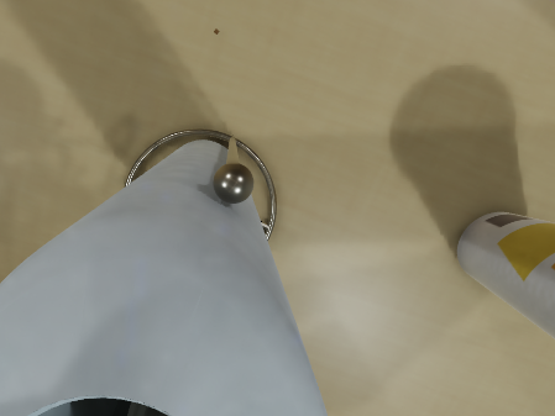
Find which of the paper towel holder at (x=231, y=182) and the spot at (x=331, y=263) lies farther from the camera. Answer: The spot at (x=331, y=263).
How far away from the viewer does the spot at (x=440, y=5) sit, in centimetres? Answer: 32.2 centimetres.
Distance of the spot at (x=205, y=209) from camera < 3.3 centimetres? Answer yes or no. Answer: No.
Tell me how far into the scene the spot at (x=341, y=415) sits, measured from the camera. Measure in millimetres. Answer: 389 millimetres.
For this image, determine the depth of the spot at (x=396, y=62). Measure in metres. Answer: 0.326 metres.
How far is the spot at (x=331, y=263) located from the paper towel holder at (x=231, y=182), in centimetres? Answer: 27.9 centimetres.
